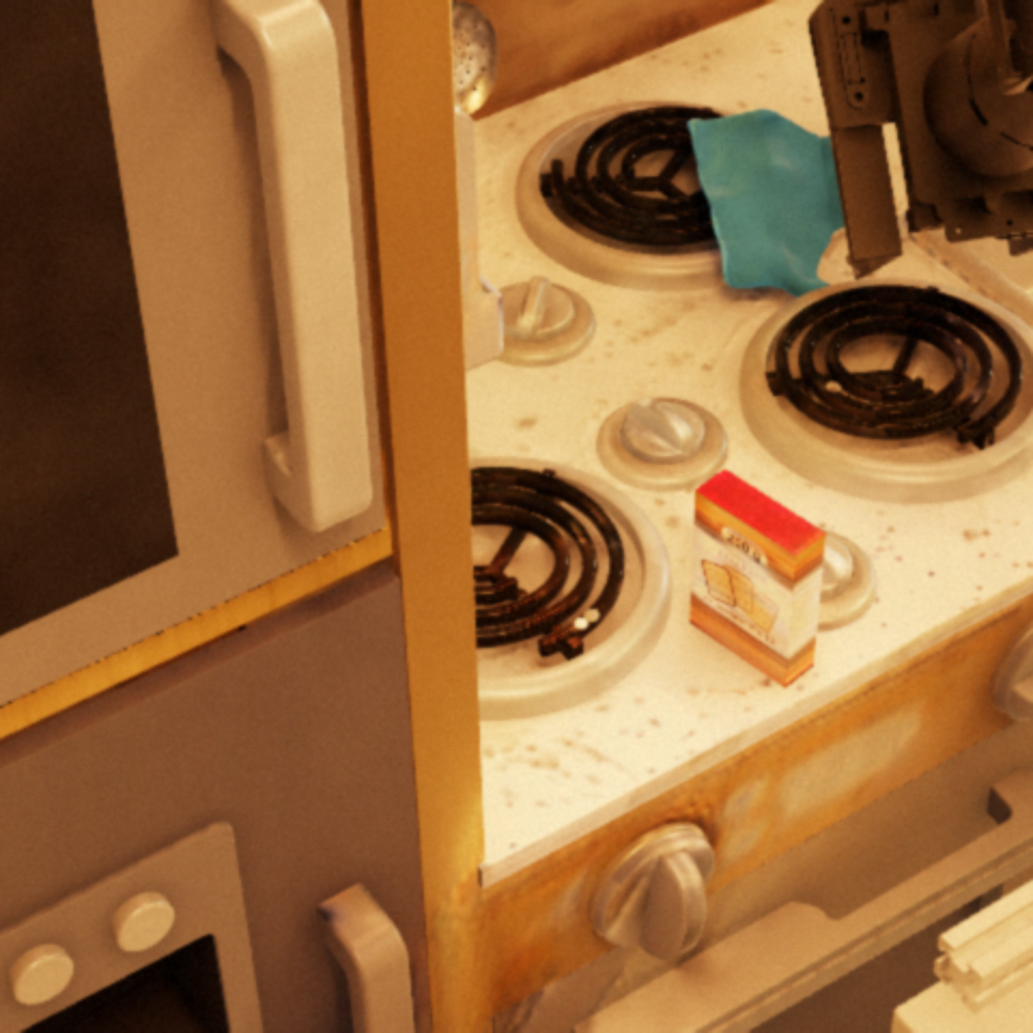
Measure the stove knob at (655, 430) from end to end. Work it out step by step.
Actual size ≈ 3.5 cm
Opposite edges: (622, 424), (704, 441)
Size in pixels = √((704 - 622)² + (441 - 424)²) = 84 px
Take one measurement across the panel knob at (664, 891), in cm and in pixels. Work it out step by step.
Actual size ≈ 3.6 cm
Opposite edges: (613, 874), (705, 905)
Size in pixels = √((705 - 613)² + (905 - 874)²) = 97 px
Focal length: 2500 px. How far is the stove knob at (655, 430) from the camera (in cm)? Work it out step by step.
Distance from the camera = focal length × actual size / size in pixels = 2500 × 3.5 / 84 = 104.2 cm
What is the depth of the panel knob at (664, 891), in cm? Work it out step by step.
Distance from the camera = focal length × actual size / size in pixels = 2500 × 3.6 / 97 = 92.8 cm
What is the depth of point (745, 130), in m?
1.136
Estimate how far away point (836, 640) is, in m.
0.952
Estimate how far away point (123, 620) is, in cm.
70.3
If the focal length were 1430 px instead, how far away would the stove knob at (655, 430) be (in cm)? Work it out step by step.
Distance from the camera = focal length × actual size / size in pixels = 1430 × 3.5 / 84 = 59.6 cm
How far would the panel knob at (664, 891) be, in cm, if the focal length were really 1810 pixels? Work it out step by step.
Distance from the camera = focal length × actual size / size in pixels = 1810 × 3.6 / 97 = 67.2 cm
